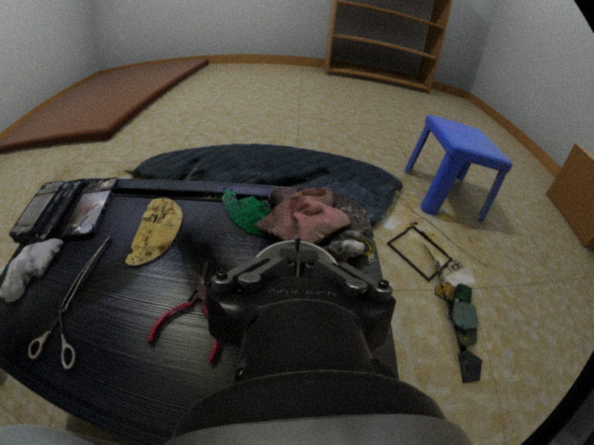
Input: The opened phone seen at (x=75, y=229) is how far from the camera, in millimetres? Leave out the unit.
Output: 321
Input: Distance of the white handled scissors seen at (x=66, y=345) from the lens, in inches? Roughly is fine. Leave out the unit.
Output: 8
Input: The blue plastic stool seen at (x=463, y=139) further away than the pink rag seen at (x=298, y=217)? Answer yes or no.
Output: yes
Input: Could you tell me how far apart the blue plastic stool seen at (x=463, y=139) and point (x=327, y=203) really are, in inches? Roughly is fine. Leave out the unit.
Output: 25
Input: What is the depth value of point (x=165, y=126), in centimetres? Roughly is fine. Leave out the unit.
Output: 118
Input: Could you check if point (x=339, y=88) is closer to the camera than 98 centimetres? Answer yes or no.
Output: no
